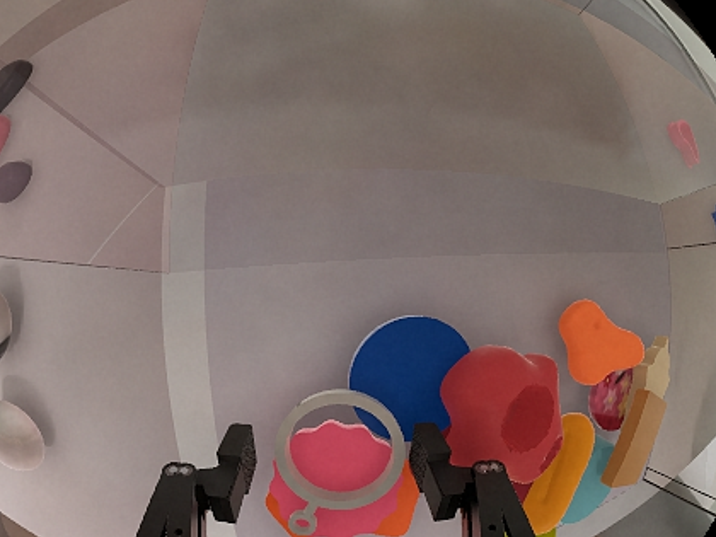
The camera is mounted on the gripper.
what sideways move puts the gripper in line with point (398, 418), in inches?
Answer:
Best guess: 1 in to the right.
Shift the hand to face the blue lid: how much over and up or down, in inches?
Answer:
That's 1 in to the right and 1 in up.
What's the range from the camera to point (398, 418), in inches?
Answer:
Maybe 4 in.
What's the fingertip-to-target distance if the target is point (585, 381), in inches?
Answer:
Around 5 in to point (585, 381).
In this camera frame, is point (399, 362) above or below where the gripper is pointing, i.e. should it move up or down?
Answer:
The answer is up.
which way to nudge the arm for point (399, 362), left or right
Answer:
Pretty sure it's right.
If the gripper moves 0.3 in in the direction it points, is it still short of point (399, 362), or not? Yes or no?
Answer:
yes
